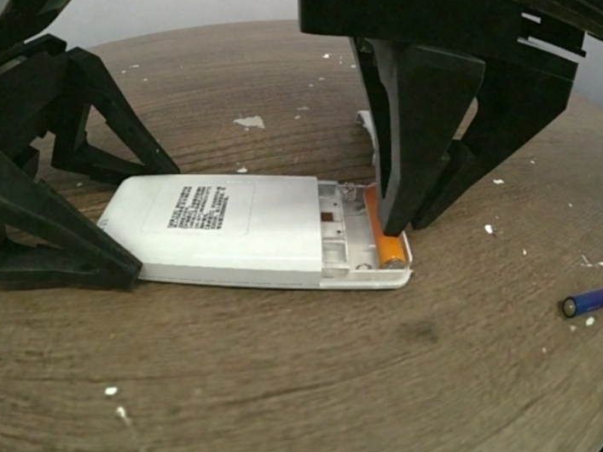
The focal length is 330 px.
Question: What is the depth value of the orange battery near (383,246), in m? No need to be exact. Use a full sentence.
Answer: The orange battery near (383,246) has a depth from the camera of 0.12 meters.

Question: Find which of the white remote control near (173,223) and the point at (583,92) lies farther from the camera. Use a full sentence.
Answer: Given the white remote control near (173,223) and the point at (583,92), the farther one from the lens is the point at (583,92).

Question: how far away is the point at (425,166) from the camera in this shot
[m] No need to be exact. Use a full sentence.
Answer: The depth at the point at (425,166) is 0.08 meters.

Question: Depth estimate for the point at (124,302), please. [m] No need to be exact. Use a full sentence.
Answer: The depth of the point at (124,302) is 0.11 meters.

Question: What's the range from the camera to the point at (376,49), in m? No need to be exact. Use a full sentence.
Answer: Seen from the camera, the point at (376,49) lies at a depth of 0.07 meters.

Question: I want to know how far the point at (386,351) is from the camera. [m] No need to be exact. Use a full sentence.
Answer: The distance between the lens and the point at (386,351) is 0.11 meters.

